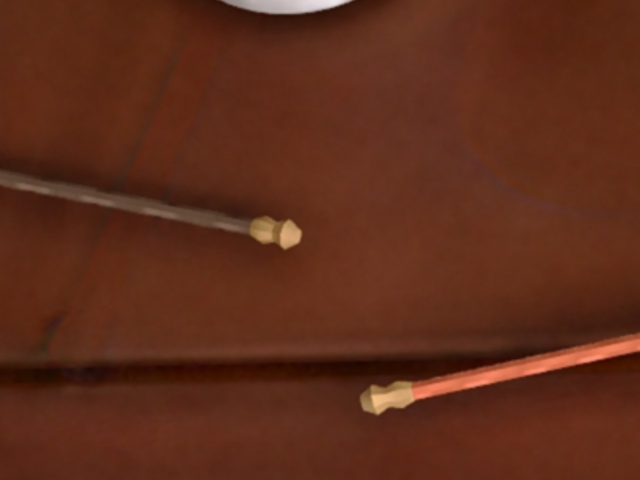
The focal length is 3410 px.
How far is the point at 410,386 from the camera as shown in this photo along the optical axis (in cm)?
52.4

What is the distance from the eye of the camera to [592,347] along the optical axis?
1.703ft

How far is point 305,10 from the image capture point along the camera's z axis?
569 mm

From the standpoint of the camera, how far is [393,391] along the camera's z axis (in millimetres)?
524

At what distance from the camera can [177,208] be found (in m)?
0.55

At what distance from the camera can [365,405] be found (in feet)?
1.72

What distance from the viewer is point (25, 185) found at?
0.56 metres

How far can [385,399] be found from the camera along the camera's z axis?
525mm

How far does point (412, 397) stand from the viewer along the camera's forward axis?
1.720ft
